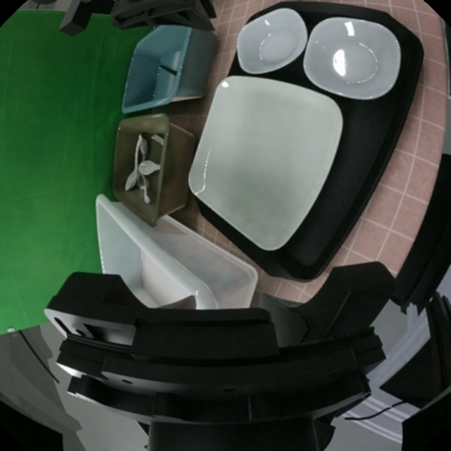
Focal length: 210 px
From the fingertips, the distance to the white dish at [274, 40] comes to 381 mm.
In this image, the white square plate at [258, 182] sits on the gripper's right.
When the surface at [416, 106] and the surface at [404, 233] are compared by distance to the fingertips, the closer is the surface at [404, 233].
Measured at the fingertips, my distance to the brown bin at [172, 171] is 300 mm.
